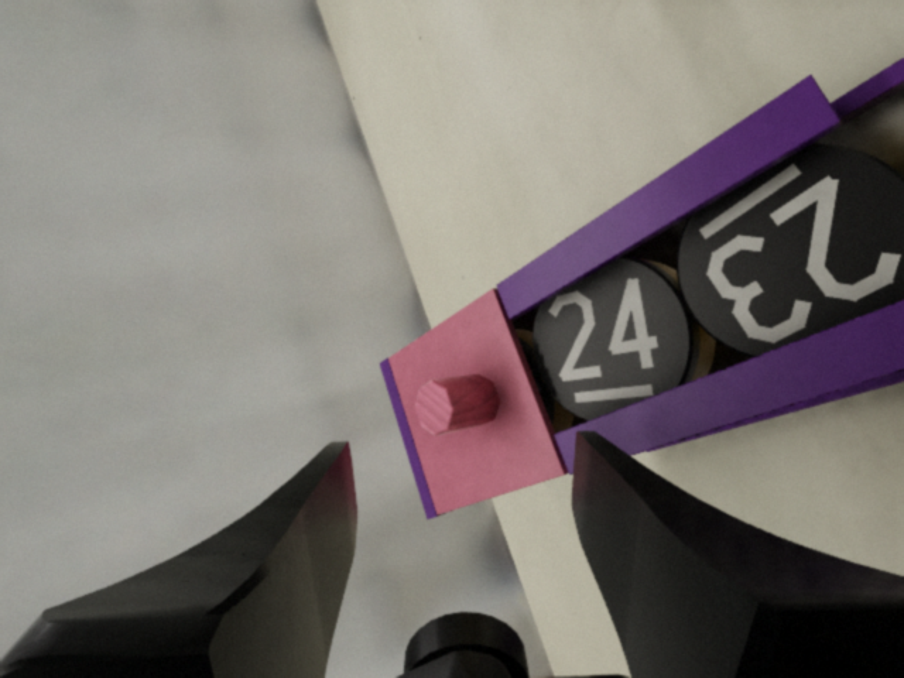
Prompt: Specify the displacement of the fingertips to the spot at pixel (x=120, y=499), resolved along the gripper's left-right, up-down and forward-back axes.
Response: 23.1 cm left / 15.3 cm down / 21.3 cm forward

Prompt: Moving forward 9 cm along where it's aimed, does the hand stay short of the chute at (x=486, y=431)? True or false?
Response: false

Prompt: Left or right: which way must the jaws travel to line up with the spot at pixel (x=626, y=380)?
Response: right

Prompt: How much farther forward along the approach axis is the spot at pixel (x=626, y=380) than the fingertips?
Response: around 3.2 cm

Prompt: how much do we shift the wrist sideways to center the fingers on the chute at (x=486, y=431)
Response: 0.9 cm right

Prompt: Guess how far the spot at pixel (x=356, y=260) is from the lens.
Response: around 48.7 cm

Prompt: Which way should I jog the tool to line it up with the spot at pixel (x=356, y=260), left or right?
Response: left

Prompt: Robot, how far up or down in your own frame do you need to shift to line up with the spot at pixel (x=626, y=380)?
Response: 1.0 cm up

